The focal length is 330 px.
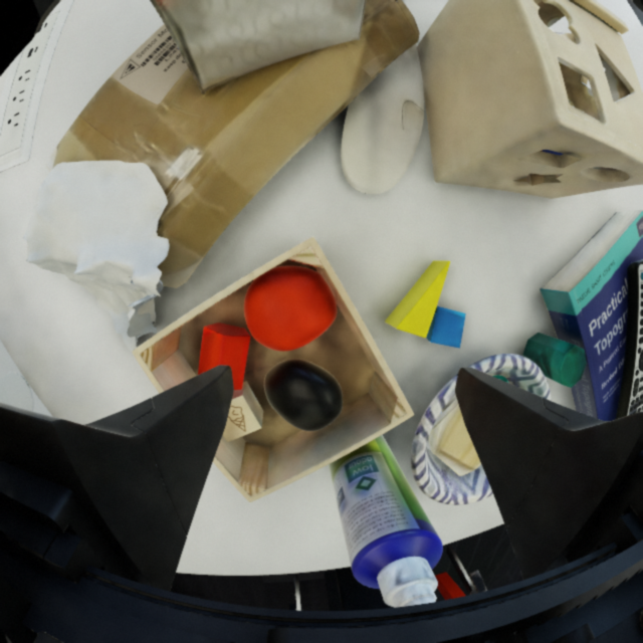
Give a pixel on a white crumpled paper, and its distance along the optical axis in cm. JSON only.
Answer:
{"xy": [82, 231], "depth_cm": 16.3}

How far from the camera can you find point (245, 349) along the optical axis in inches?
8.65

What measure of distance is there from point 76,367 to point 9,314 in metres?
0.100

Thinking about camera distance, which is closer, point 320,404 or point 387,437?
point 320,404

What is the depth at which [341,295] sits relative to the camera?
0.185 metres

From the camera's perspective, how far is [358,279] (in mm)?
246

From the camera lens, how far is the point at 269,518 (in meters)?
0.277

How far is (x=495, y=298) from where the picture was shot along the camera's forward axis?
0.862ft

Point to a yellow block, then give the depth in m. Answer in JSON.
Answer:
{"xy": [419, 311], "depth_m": 0.226}

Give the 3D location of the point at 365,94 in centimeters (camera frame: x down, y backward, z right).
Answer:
(-17.4, -20.7, 3.4)

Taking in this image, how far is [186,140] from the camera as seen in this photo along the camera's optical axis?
6.56 inches

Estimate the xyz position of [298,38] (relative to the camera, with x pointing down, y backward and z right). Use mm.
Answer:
(-166, -141, -13)

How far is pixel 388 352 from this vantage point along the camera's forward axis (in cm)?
25.9

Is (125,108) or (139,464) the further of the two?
(125,108)

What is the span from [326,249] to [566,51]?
22.1 cm

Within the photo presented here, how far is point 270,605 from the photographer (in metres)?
1.245

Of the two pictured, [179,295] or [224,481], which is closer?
[179,295]

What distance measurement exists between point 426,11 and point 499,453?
0.373m

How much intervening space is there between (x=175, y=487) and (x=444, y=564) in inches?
74.61
